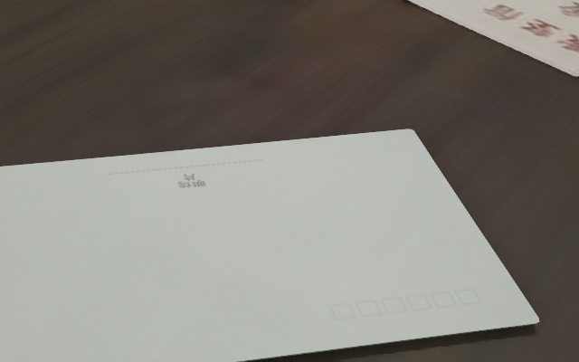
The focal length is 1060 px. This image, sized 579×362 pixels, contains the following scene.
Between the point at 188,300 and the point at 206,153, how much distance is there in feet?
0.23

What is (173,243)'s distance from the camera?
0.28 meters

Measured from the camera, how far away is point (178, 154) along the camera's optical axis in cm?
32.0

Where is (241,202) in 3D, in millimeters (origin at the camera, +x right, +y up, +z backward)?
(-14, -6, -301)

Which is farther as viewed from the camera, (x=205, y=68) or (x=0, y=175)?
(x=205, y=68)

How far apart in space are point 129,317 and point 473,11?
0.23 meters

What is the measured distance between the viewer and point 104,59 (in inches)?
14.51

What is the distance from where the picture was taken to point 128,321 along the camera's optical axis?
0.839 feet

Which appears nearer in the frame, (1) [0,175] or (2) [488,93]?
(1) [0,175]

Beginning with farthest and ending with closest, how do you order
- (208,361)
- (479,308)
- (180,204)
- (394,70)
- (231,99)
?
1. (394,70)
2. (231,99)
3. (180,204)
4. (479,308)
5. (208,361)

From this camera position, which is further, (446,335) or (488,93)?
(488,93)

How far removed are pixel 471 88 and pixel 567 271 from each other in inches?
3.95

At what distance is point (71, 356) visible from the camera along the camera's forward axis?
0.802 ft

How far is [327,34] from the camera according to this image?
399 mm

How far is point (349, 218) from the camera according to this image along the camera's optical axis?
29.8 centimetres

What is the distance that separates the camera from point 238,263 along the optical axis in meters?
0.28

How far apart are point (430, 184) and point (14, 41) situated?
6.23 inches

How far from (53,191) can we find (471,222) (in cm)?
11.8

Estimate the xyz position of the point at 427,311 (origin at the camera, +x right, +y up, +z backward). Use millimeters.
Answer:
(35, -33, -268)

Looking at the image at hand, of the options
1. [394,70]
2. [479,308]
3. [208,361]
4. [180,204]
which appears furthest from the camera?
[394,70]

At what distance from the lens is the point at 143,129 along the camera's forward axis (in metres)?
0.33

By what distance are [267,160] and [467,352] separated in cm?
9.1

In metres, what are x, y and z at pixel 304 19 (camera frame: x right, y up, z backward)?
(0.006, 0.062, -0.408)
